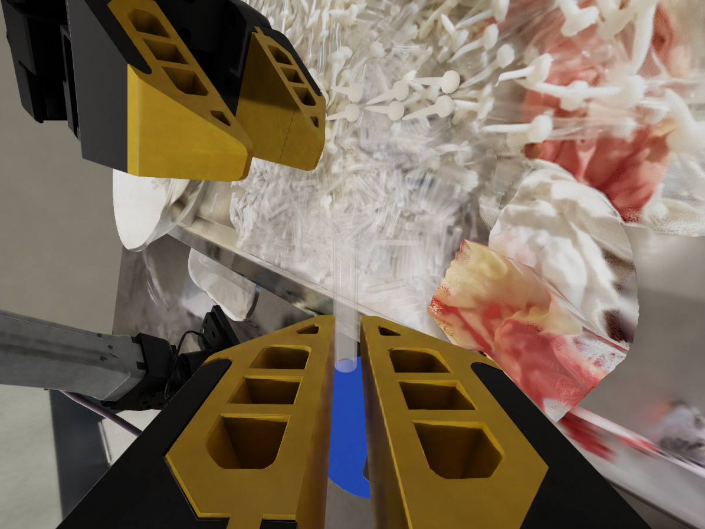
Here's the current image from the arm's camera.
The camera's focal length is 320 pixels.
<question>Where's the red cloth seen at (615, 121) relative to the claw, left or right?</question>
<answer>right</answer>
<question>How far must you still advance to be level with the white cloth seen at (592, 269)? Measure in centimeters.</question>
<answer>8</answer>
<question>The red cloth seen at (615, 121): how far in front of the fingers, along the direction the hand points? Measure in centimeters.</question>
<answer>14</answer>
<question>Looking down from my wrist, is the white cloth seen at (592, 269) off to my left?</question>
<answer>No</answer>
